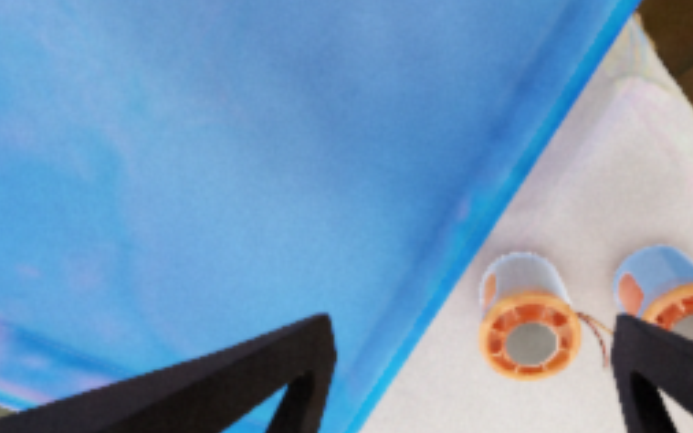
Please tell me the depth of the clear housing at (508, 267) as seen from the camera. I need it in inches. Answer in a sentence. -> The photo places the clear housing at (508, 267) at a depth of 9.7 inches.
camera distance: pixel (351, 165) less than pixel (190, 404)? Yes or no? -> no
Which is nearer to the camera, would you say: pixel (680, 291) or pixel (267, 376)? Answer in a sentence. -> Of pixel (680, 291) and pixel (267, 376), the shallower in depth is pixel (267, 376).
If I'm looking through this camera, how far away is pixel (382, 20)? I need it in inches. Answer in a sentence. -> In this image, the depth of pixel (382, 20) is roughly 7.3 inches.
